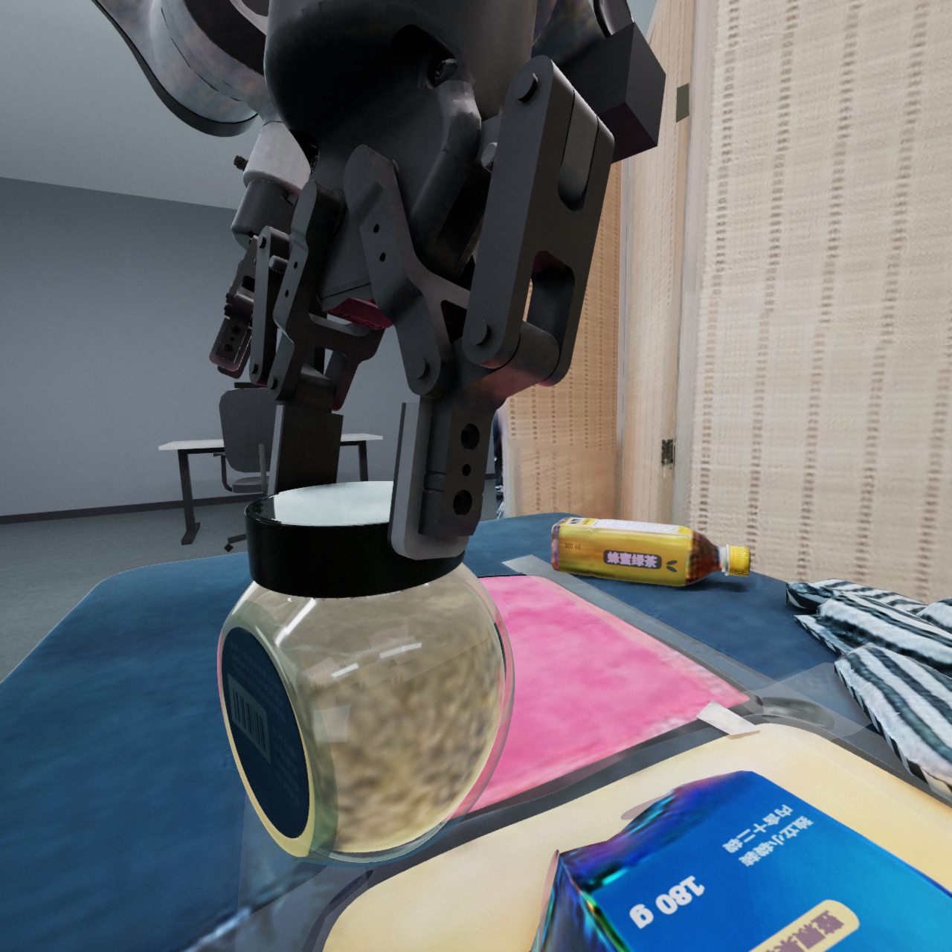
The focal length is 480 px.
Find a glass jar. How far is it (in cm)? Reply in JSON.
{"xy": [355, 718], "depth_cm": 11.1}
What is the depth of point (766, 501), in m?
0.712
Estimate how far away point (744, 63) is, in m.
0.655
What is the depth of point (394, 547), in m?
0.116
